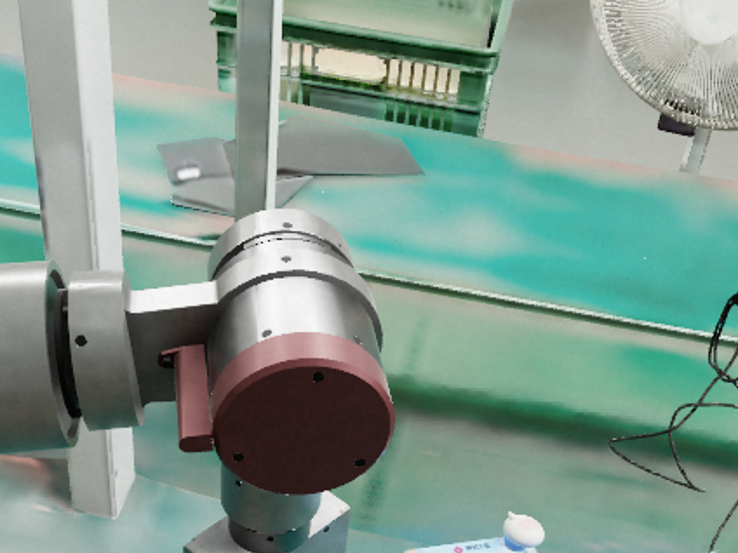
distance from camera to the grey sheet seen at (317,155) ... 142.8 cm.
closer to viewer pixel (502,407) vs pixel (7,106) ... Pixel (502,407).
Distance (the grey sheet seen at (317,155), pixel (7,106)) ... 41.7 cm.
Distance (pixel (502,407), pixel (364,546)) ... 25.0 cm.
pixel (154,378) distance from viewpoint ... 42.1 cm.
